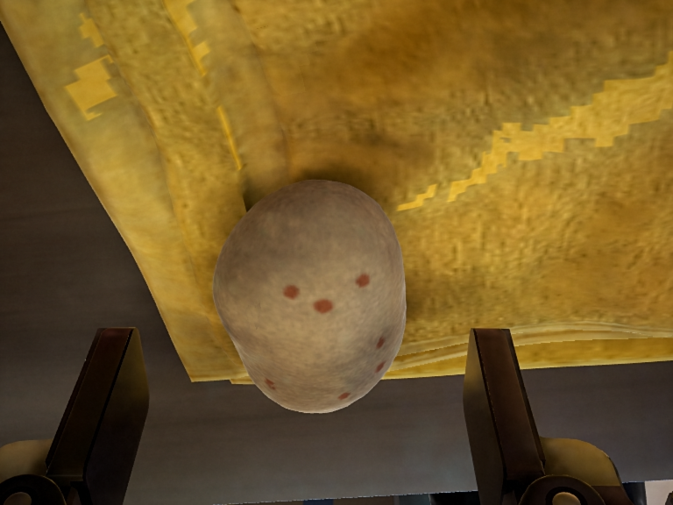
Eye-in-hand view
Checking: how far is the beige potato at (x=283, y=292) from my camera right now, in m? The camera is 0.154 m from the beige potato at (x=283, y=292).
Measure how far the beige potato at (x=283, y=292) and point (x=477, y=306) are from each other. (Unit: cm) 7.4 cm or so.
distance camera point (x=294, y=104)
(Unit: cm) Somewhere near 16.5 cm.
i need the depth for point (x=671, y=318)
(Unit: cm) It's about 20.9 cm away.
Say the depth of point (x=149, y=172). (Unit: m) Approximately 0.174 m.
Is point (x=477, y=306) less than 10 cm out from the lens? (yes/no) no
